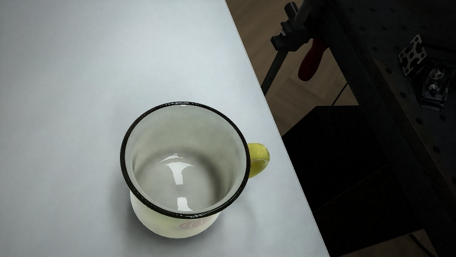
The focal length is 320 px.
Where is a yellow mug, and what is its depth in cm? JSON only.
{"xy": [200, 148], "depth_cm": 31.1}
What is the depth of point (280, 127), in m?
1.280
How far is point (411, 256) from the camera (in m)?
1.116
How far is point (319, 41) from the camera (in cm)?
47.8
